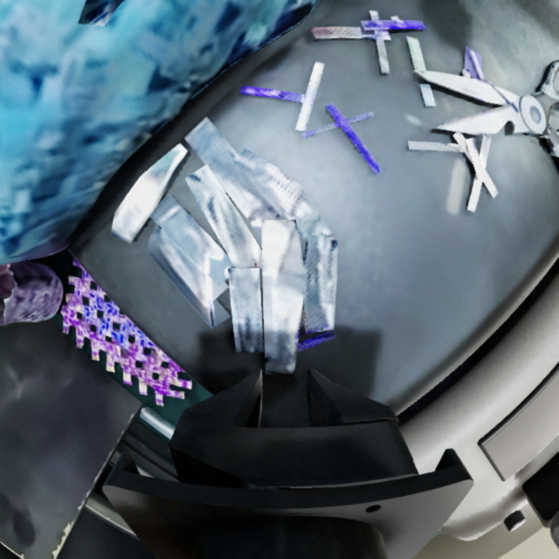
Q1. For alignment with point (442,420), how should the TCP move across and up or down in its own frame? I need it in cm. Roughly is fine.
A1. Move 15 cm to the right and 9 cm down.

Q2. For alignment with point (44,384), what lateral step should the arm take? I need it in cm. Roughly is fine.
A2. Best guess: 34 cm to the left.

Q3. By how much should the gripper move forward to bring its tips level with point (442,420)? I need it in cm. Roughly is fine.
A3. 4 cm.

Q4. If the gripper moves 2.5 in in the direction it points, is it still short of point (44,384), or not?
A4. yes

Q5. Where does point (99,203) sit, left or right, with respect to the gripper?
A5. Pretty sure it's left.

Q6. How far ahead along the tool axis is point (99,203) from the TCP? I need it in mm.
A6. Around 6 mm to go.

